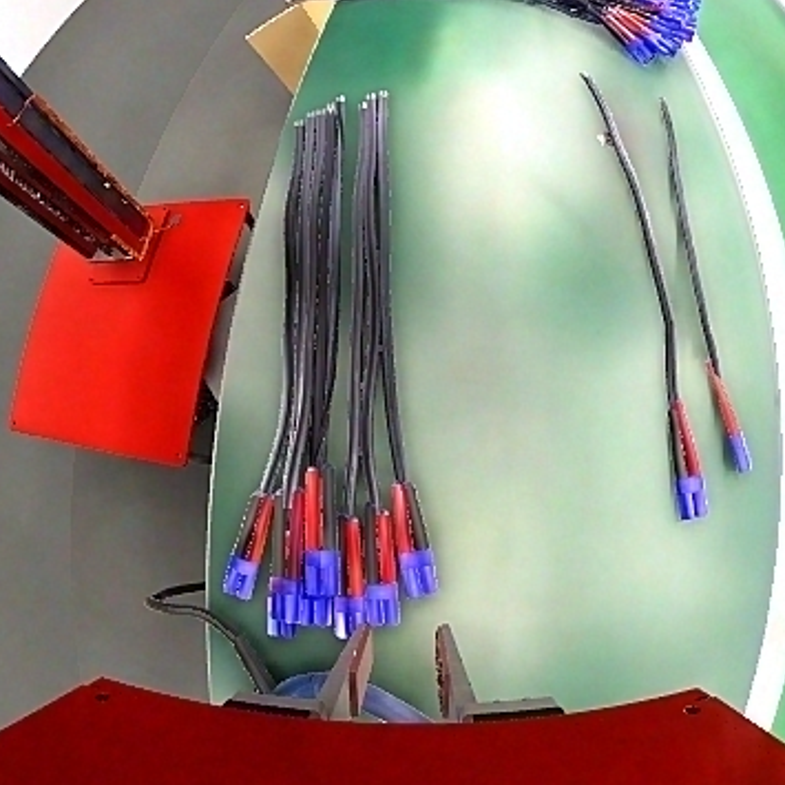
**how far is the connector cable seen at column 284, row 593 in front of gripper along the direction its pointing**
about 2 centimetres

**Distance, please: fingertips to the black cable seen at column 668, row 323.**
about 24 centimetres

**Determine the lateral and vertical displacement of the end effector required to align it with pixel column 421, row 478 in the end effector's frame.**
1 centimetre right, 8 centimetres up

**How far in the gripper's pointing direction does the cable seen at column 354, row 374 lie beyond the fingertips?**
about 4 centimetres

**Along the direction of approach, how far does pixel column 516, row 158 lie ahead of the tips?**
about 4 centimetres

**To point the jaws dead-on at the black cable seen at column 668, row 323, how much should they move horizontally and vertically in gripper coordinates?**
17 centimetres right, 17 centimetres up

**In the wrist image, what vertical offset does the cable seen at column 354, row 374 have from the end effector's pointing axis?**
14 centimetres up

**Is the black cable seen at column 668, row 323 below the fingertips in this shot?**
no

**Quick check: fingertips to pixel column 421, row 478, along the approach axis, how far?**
about 4 centimetres

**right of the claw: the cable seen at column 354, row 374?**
no

